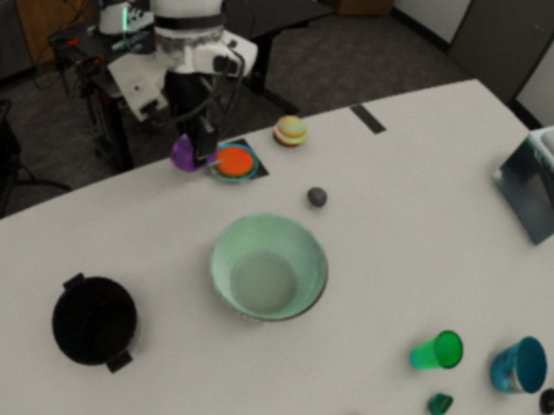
### If I'm looking through this camera, how far away is the green bowl near (245, 256) (inches)?
~19.8 in.

### If I'm looking through this camera, how far away is the blue round container near (527, 354) (inches)?
~17.3 in.

### If I'm looking through this camera, how far away is the purple fruit near (183, 151) (inches)?
~18.8 in.

### If I'm looking through this camera, how far away is pixel (492, 297) (inches)?
~21.5 in.

### If I'm looking through this camera, how far away is pixel (10, 372) (inches)?
~12.3 in.

